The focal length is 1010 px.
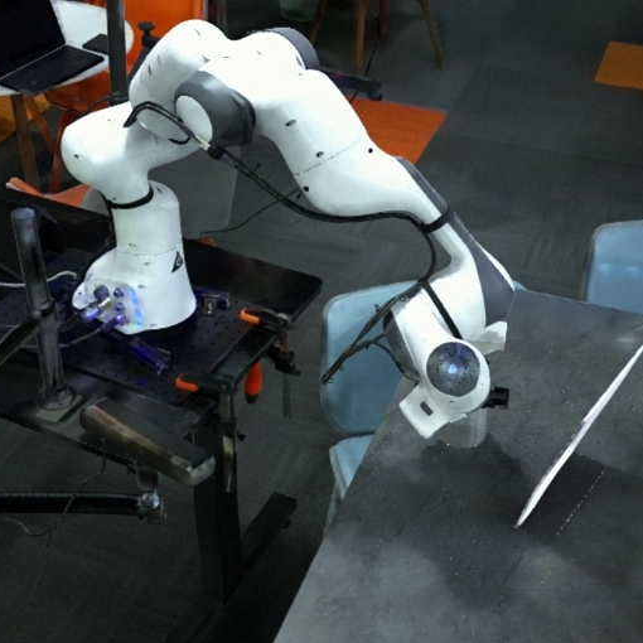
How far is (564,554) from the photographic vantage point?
1.470 m

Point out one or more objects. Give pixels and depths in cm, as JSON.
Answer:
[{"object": "white sign", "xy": [570, 479], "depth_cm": 158.8}]

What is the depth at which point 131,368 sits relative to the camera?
175.0 centimetres

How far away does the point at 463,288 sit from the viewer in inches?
52.60

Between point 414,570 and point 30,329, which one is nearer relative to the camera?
point 414,570

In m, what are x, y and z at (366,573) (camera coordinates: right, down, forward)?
(0.063, 0.357, 1.437)

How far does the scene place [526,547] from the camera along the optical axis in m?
1.479

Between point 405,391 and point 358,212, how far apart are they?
0.528 meters

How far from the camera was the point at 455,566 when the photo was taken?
4.753 ft

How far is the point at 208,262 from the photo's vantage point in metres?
2.042

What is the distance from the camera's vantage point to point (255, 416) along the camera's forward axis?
10.386ft

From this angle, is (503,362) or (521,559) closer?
(521,559)

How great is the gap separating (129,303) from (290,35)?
59.9 centimetres

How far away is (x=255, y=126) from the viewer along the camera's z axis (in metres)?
1.313

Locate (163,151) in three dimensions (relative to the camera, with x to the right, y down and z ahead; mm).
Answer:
(-250, -268, 1603)

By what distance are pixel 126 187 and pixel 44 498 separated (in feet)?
1.923

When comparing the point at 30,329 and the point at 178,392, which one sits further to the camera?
the point at 178,392

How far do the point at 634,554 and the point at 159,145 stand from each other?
94.4cm
